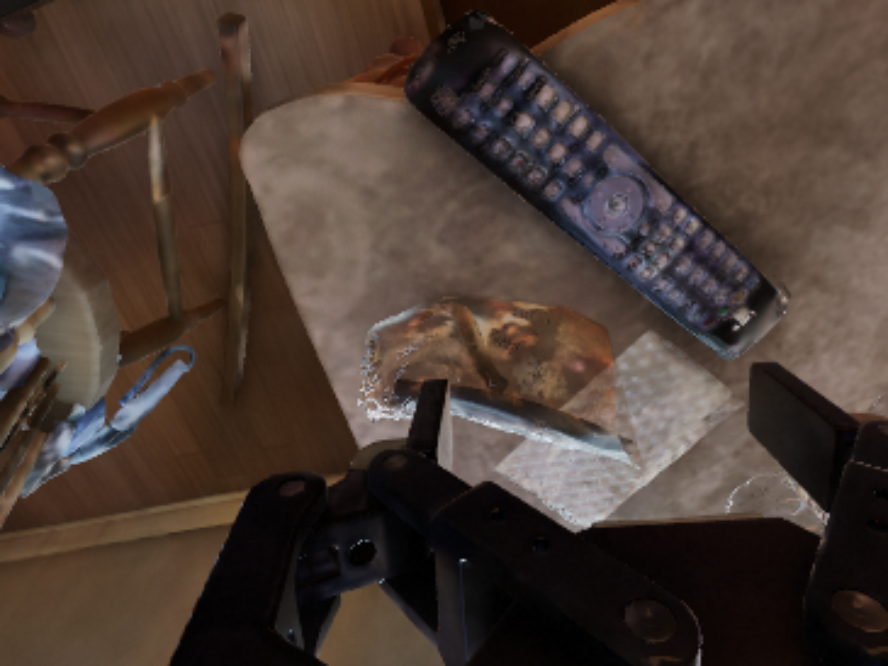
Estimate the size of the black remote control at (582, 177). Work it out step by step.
Actual span ≈ 20.8 cm
Edges: (430, 42), (763, 337)
Span in the image = √((763 − 430)² + (337 − 42)²) = 445 px
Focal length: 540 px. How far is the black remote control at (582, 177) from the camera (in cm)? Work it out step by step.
Distance from the camera = focal length × actual span / span in the image = 540 × 20.8 / 445 = 25.2 cm
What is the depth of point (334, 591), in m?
0.10
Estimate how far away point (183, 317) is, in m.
0.78
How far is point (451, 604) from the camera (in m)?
0.09
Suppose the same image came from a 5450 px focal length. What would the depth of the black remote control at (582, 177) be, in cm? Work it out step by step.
Distance from the camera = focal length × actual span / span in the image = 5450 × 20.8 / 445 = 254.7 cm
